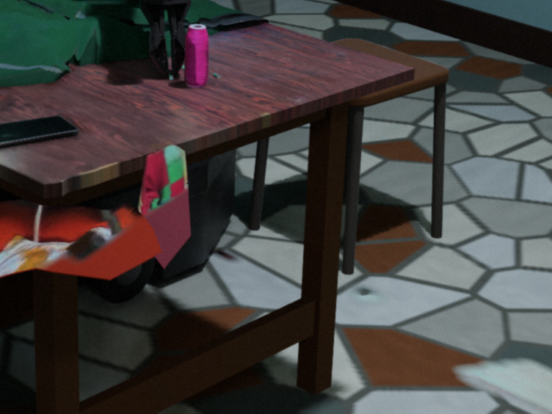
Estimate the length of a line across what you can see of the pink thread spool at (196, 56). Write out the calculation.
True size ≈ 10.8 cm
Edges: (196, 24), (196, 87)
Apparent size = 87 - 24 = 63 px
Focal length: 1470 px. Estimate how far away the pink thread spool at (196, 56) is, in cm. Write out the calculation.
Depth = focal length · true size / apparent size = 1470 · 10.8 / 63 = 252.0 cm
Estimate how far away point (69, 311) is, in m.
2.358
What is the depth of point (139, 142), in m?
2.296
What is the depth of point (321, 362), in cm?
293.7
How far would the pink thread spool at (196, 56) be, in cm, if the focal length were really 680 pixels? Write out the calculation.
Depth = focal length · true size / apparent size = 680 · 10.8 / 63 = 116.6 cm
